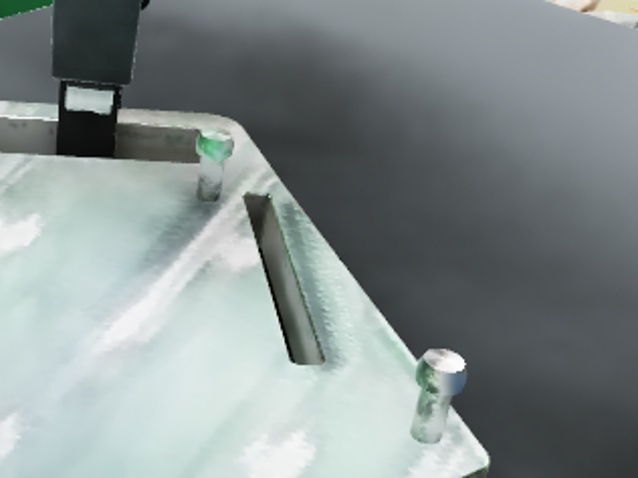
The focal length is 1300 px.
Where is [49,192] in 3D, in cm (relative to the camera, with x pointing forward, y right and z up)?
(41.5, -8.7, 1.5)

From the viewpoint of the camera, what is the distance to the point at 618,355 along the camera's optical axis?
1.393 feet

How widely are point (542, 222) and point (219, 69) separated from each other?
17.4 cm

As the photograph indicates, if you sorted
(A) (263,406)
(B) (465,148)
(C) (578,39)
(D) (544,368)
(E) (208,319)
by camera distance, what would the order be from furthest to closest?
(C) (578,39) > (B) (465,148) > (D) (544,368) > (E) (208,319) > (A) (263,406)

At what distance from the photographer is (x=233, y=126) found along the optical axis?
48.3 cm

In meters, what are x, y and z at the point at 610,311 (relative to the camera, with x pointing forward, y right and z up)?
(0.449, 0.097, -0.024)

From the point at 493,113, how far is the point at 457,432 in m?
0.279

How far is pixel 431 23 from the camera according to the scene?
2.270ft

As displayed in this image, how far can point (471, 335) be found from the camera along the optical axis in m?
0.422

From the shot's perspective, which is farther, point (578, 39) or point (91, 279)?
point (578, 39)

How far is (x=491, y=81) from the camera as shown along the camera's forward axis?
2.058 ft

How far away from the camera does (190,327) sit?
1.176 feet

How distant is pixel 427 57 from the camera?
0.645 meters

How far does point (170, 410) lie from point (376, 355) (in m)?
0.066

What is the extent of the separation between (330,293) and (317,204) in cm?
10.4

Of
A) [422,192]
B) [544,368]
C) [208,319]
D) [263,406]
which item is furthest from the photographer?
[422,192]

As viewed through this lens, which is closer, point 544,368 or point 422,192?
point 544,368

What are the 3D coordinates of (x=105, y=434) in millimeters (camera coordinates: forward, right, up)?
(311, -52, -48)

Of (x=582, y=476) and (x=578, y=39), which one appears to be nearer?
(x=582, y=476)

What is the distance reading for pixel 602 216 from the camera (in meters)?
0.514

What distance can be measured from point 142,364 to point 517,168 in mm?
247

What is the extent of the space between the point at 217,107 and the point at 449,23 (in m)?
0.188

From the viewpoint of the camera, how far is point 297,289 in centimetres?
39.0
